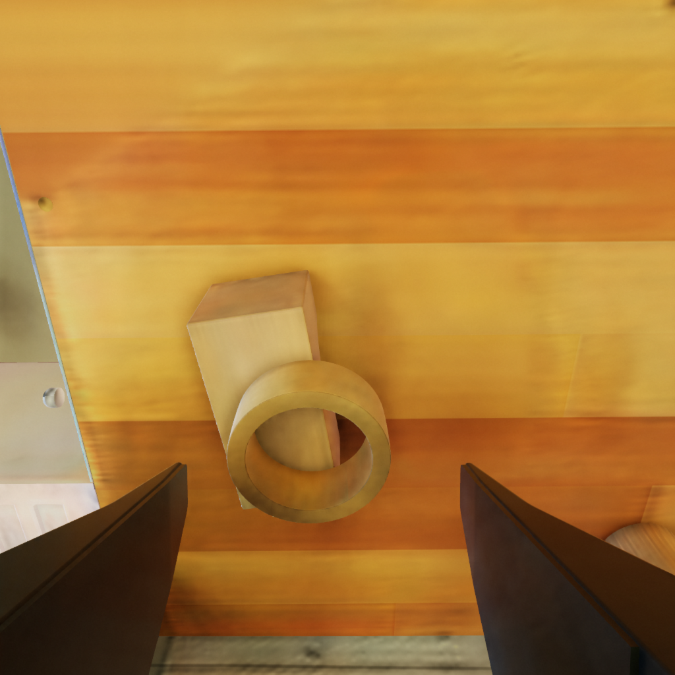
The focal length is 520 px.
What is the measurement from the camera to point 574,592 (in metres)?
0.073

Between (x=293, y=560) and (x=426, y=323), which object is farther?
(x=293, y=560)

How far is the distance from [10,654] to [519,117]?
0.148 metres

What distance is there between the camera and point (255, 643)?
21.8cm

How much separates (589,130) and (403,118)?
49mm

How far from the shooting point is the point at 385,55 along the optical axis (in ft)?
0.424

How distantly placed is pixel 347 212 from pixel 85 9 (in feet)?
0.260

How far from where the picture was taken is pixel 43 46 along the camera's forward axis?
12.8cm

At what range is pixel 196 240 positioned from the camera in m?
0.149

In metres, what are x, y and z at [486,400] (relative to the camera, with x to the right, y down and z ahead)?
(0.049, 0.021, 0.172)

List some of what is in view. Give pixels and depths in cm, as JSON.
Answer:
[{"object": "wooden ring", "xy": [350, 489], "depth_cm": 13.4}]

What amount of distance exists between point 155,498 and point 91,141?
0.094 m

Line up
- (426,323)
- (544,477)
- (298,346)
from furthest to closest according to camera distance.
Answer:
(544,477) → (426,323) → (298,346)

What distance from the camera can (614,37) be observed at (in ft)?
0.419

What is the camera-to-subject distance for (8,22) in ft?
0.413

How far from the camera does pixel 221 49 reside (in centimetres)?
12.8

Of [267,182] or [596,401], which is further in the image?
[596,401]

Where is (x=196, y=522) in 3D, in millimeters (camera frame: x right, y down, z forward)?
(-52, 69, 194)
